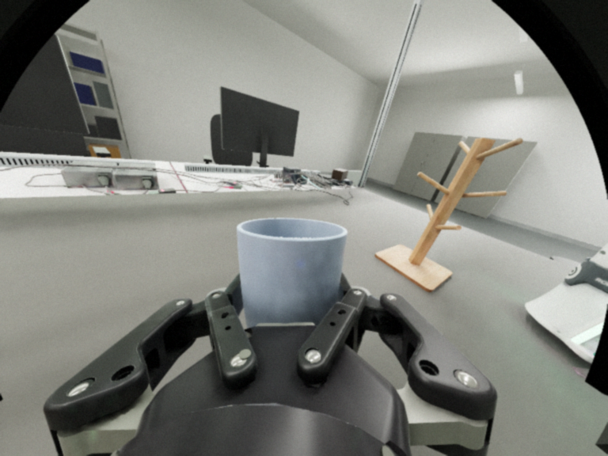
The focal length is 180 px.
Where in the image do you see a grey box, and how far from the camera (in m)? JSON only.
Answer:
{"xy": [70, 172], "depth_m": 0.586}

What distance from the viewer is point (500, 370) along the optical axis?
0.278 m

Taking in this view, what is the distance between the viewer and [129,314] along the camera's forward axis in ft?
0.850

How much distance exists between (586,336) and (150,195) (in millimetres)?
1116

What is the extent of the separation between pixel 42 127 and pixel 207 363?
1364mm

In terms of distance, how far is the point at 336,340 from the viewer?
70 millimetres

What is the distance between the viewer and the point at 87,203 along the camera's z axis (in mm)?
517

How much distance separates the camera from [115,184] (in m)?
0.667

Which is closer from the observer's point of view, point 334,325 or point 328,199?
point 334,325

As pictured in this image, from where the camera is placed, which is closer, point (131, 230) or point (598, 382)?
point (598, 382)

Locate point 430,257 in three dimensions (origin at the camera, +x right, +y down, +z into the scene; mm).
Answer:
(410, 96, 575)

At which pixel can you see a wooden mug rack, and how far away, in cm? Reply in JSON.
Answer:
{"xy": [422, 270], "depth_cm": 48.1}

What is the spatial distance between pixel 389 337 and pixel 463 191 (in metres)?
0.461

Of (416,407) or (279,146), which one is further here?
(279,146)

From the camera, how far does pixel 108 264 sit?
0.335 metres

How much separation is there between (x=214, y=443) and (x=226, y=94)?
143.8cm

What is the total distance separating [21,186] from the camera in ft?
1.825

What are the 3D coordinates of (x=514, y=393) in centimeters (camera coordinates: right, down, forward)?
(30.0, 23.6, 25.2)

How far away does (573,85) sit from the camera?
0.9 cm
